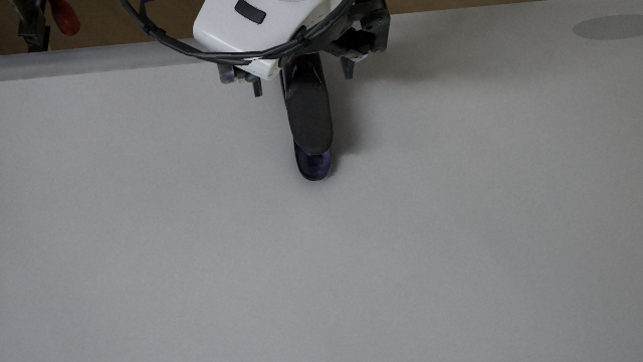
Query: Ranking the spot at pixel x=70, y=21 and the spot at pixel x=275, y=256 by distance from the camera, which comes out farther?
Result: The spot at pixel x=70, y=21.
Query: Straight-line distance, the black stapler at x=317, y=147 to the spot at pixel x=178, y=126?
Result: Around 6.2in.
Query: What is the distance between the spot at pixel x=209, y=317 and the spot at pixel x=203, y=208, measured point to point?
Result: Around 4.1in.
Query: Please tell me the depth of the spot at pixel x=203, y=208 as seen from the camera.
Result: Around 31.8in.
